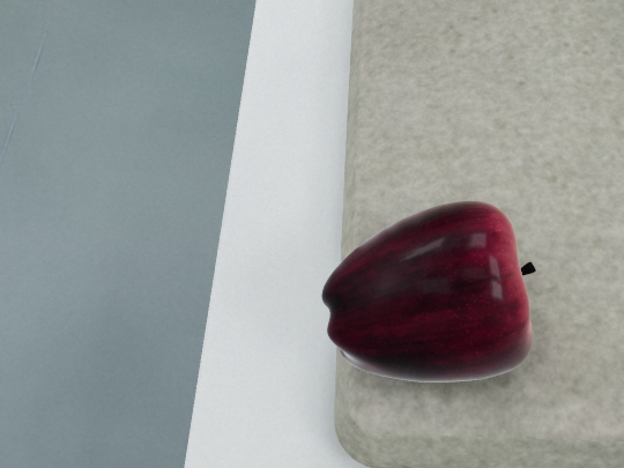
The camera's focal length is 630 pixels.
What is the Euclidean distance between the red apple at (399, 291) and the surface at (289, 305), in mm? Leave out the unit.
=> 136
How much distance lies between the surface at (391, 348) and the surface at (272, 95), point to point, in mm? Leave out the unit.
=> 246
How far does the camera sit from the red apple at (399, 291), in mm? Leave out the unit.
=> 210
